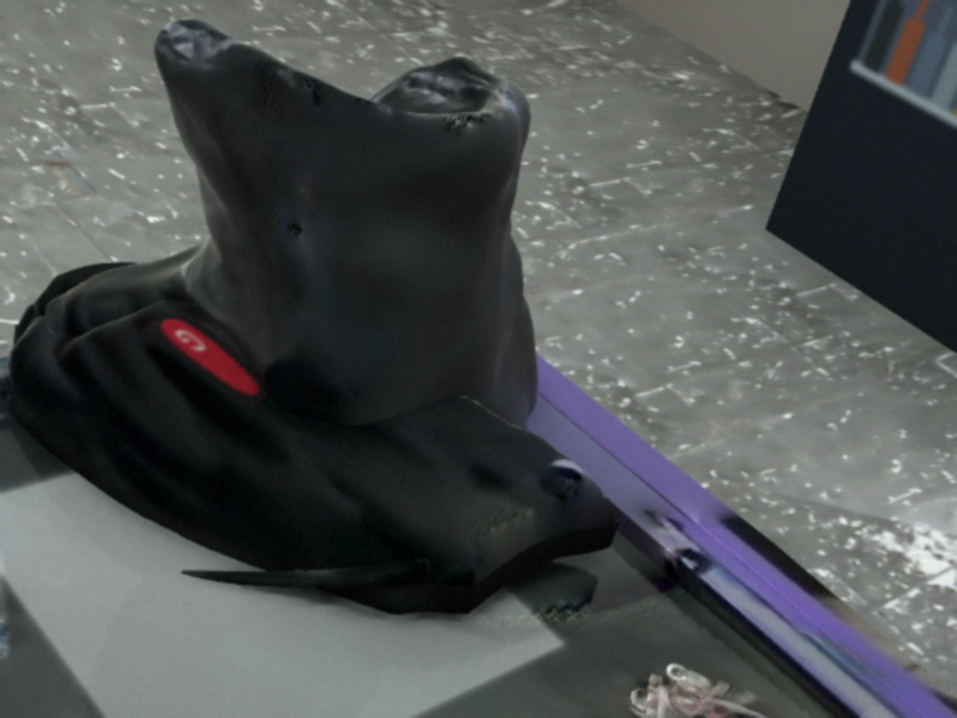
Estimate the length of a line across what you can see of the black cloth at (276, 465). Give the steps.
Physical size ≈ 37.1 cm
Opposite edges: (9, 354), (529, 571)
Size in the image = √((529 − 9)² + (571 − 354)²) = 563 px
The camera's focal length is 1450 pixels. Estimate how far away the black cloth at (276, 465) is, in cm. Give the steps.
Distance = focal length × physical size / size in the image = 1450 × 37.1 / 563 = 95.6 cm
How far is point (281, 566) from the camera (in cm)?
88.6
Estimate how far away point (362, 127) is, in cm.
82.0
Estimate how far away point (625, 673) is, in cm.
88.6
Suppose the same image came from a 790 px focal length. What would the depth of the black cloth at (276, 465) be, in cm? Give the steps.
Distance = focal length × physical size / size in the image = 790 × 37.1 / 563 = 52.1 cm
